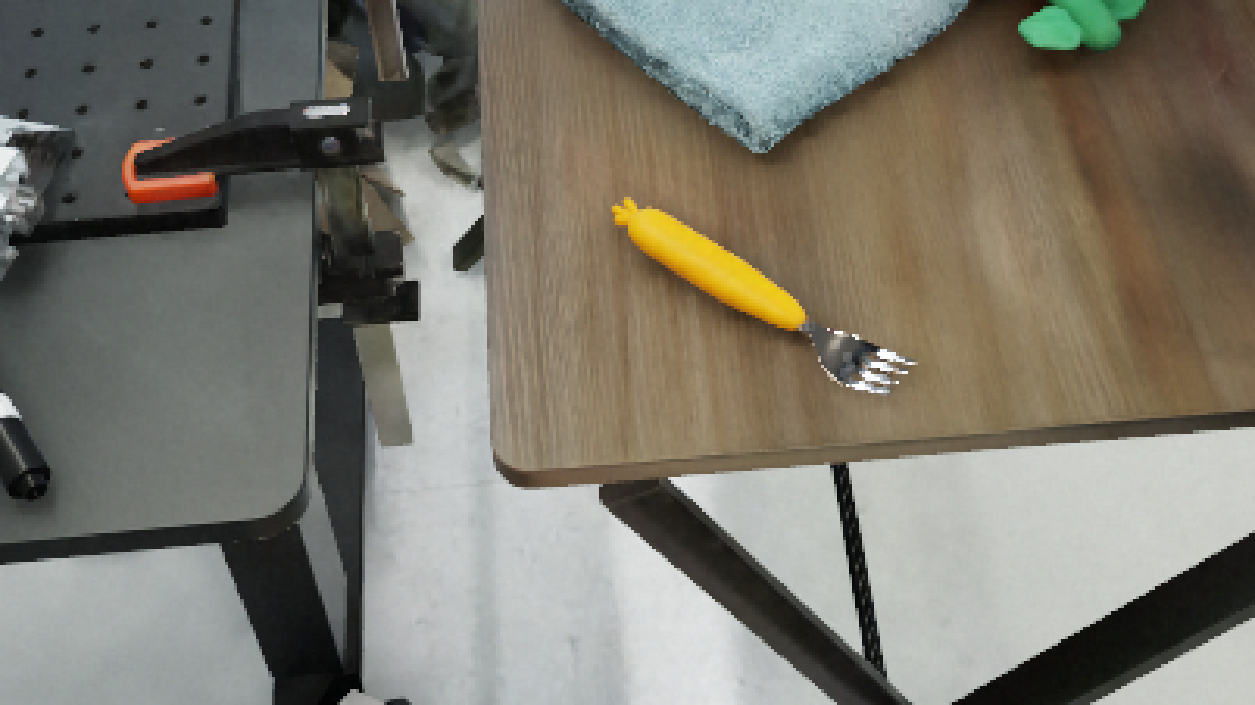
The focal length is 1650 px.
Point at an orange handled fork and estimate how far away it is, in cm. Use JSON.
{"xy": [735, 288], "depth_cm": 70.3}
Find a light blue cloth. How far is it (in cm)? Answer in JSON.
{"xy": [797, 4], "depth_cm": 80.8}
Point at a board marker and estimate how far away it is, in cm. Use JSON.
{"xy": [4, 453], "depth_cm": 60.5}
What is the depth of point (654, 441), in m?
0.67
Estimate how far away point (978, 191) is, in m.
0.76
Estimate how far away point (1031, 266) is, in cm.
73.2
